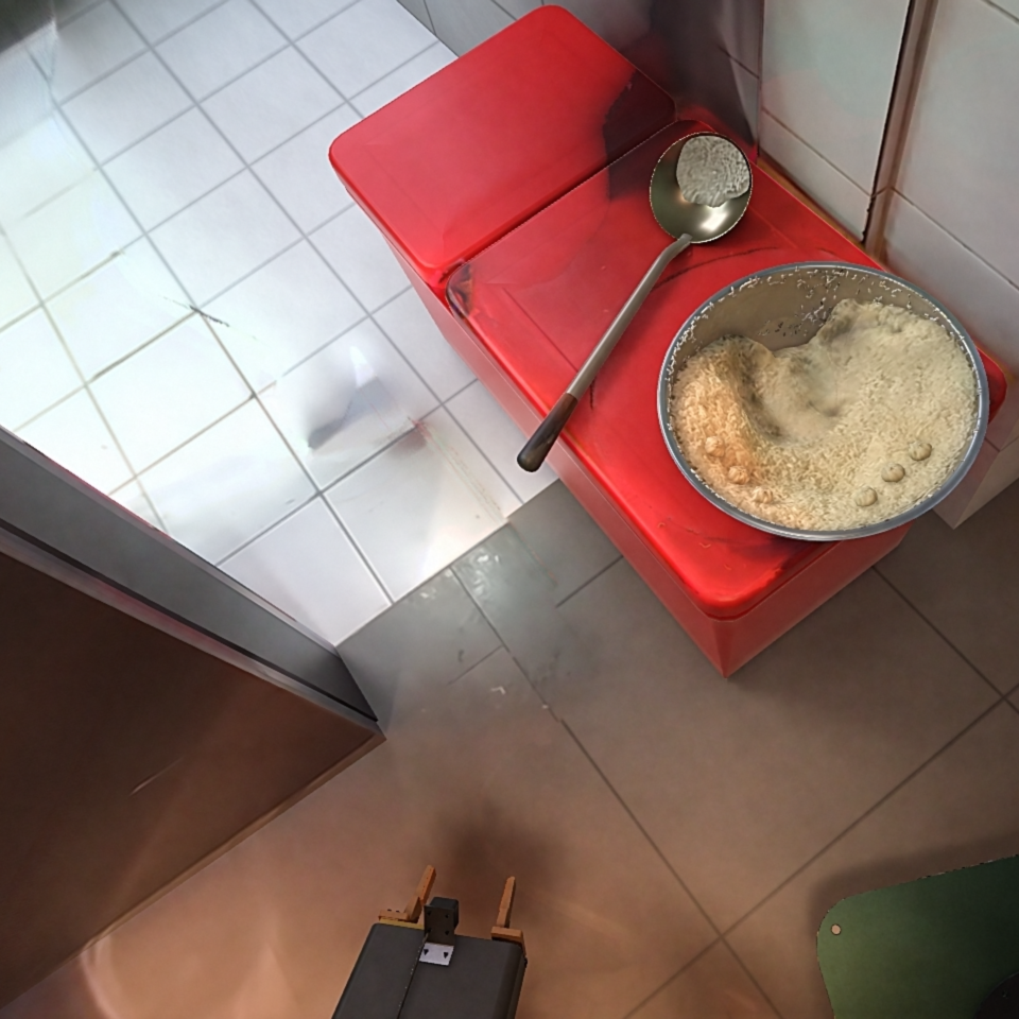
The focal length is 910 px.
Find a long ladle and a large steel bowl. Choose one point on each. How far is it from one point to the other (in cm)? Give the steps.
Long ladle: at (694, 189), depth ≈ 128.0 cm
Large steel bowl: at (787, 318), depth ≈ 113.7 cm
Offset across the image ≈ 23.4 cm
Depth offset = 128.0 - 113.7 = 14.3 cm
Total distance = √(offset across the image² + depth offset²) = √(23.4² + 14.3²) = 27.4 cm
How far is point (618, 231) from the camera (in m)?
1.300
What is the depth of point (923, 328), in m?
1.035
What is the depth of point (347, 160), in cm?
144.7
